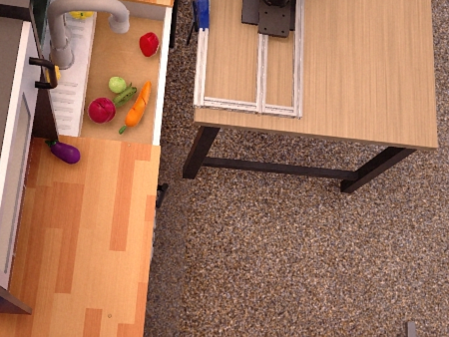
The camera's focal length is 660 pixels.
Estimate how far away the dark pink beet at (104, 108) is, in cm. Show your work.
Physical size ≈ 11.3 cm
Endpoints: (88, 116), (134, 94)
Size in the image = √((134 − 88)² + (116 − 94)²) = 51 px
Depth = focal length × physical size ÷ size in the image = 660 × 11.3 ÷ 51 = 146.2 cm
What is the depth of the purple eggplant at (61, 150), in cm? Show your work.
Physical size ≈ 7.5 cm
Endpoints: (45, 142), (79, 159)
Size in the image = √((79 − 45)² + (159 − 142)²) = 38 px
Depth = focal length × physical size ÷ size in the image = 660 × 7.5 ÷ 38 = 130.3 cm
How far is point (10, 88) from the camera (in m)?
0.804
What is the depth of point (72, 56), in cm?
134.0
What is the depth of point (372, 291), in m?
1.924
